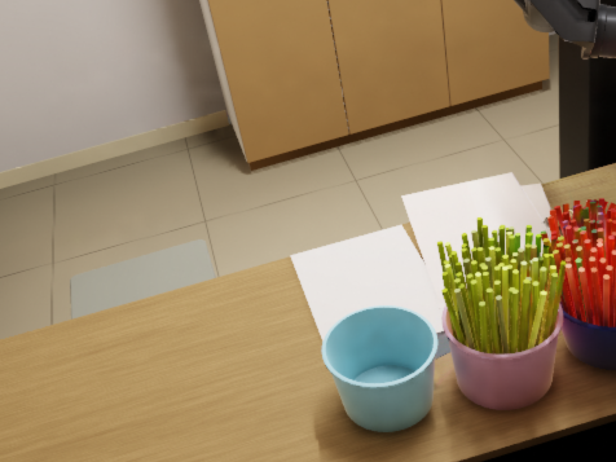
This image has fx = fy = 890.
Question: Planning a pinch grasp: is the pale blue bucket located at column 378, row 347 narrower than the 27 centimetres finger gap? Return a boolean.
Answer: true

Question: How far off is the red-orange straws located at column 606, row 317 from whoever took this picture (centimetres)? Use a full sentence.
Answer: The distance between the lens and the red-orange straws located at column 606, row 317 is 117.4 centimetres.

